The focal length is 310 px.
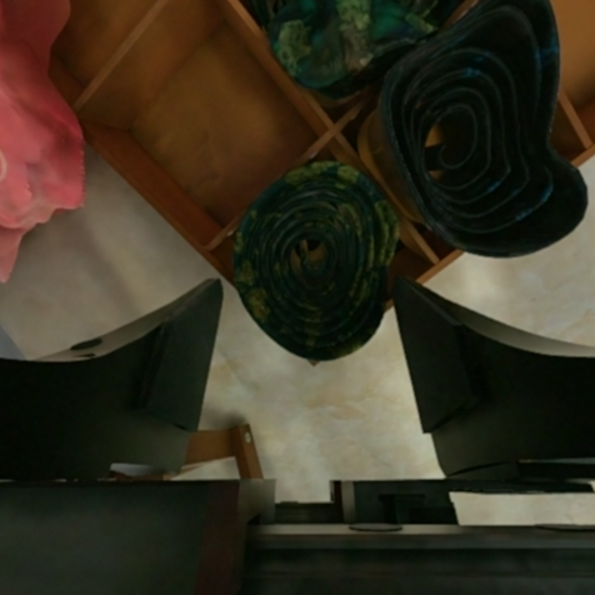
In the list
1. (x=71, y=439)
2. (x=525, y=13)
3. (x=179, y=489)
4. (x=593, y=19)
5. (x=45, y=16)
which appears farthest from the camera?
(x=593, y=19)

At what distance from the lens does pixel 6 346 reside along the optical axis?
0.281 meters

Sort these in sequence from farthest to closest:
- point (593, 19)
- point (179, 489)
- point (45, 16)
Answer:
point (593, 19)
point (45, 16)
point (179, 489)

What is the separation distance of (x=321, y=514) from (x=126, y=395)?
0.219 feet

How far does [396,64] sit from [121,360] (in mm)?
123

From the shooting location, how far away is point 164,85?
0.164m

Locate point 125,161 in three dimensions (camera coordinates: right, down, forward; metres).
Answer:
(-0.083, -0.066, 0.145)

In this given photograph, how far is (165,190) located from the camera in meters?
0.162

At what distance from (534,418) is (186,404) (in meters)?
0.100

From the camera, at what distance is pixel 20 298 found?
21.9 centimetres

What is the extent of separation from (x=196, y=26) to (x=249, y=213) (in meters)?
0.101

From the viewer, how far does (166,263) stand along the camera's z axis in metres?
0.209

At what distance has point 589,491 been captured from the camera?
70 millimetres

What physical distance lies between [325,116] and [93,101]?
105mm

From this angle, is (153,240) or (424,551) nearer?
(424,551)

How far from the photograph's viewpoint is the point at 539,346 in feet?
0.224

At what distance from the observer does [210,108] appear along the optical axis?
169 mm

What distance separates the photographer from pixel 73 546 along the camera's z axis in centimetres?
2.7

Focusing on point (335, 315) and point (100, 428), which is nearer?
point (100, 428)

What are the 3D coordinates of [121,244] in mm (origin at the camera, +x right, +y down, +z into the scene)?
(-117, -37, 204)

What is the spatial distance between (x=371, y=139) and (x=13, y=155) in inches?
6.10

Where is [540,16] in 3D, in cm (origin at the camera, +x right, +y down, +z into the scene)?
(8.0, -9.3, 9.5)
